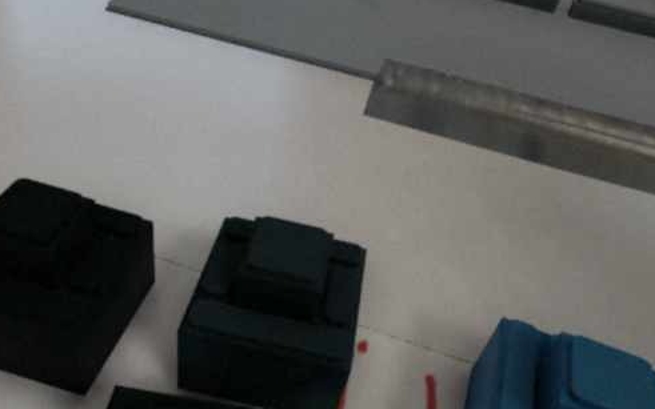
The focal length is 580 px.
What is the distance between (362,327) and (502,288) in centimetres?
4.2

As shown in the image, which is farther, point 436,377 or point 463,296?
point 463,296

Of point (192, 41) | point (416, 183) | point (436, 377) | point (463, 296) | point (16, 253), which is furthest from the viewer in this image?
point (192, 41)

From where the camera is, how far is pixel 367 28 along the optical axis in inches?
10.21

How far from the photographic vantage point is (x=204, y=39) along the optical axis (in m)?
0.233

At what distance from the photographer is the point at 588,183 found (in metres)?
0.200

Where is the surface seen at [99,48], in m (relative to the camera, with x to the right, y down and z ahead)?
(-0.084, -0.058, 0.213)

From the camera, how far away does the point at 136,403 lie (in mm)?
89

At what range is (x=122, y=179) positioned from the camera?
0.526 feet

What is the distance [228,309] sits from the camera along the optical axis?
0.106 meters

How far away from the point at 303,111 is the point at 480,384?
0.118 m

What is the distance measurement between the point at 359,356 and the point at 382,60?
14.3 cm

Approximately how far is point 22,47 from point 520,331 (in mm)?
190

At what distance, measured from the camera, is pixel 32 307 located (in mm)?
98

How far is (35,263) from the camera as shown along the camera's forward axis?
100 mm

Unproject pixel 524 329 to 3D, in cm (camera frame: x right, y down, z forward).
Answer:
(3.9, 2.5, 11.5)

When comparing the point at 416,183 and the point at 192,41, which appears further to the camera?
the point at 192,41
